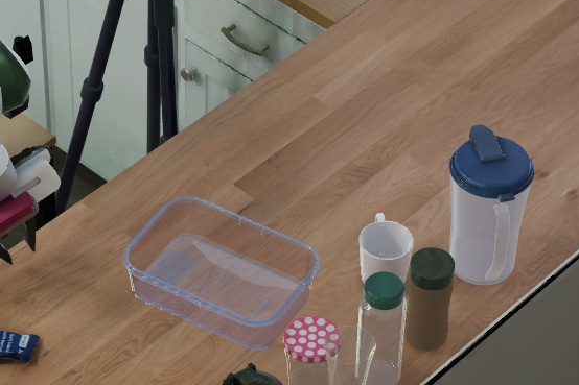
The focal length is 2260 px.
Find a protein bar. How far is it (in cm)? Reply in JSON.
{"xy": [20, 343], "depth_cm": 336.0}
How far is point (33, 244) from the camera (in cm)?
347.4
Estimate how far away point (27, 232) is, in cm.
344.9
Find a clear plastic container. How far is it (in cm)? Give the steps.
Position in the image: (209, 280)
Endpoints: (138, 233), (301, 307)
Span in pixels = √((301 − 138)² + (307 − 233)²) = 179 px
True span ≈ 27.8 cm
Depth = focal length × true span ÷ span in pixels = 2260 × 27.8 ÷ 179 = 351.0 cm
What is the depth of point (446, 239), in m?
3.58
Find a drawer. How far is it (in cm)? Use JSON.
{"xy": [210, 4], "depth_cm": 424.5}
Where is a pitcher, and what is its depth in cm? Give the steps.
Position in the image: (485, 234)
Endpoints: (450, 228), (518, 236)
Span in pixels = √((518 − 450)² + (236 − 228)²) = 68 px
True span ≈ 10.4 cm
Depth = focal length × true span ÷ span in pixels = 2260 × 10.4 ÷ 68 = 345.6 cm
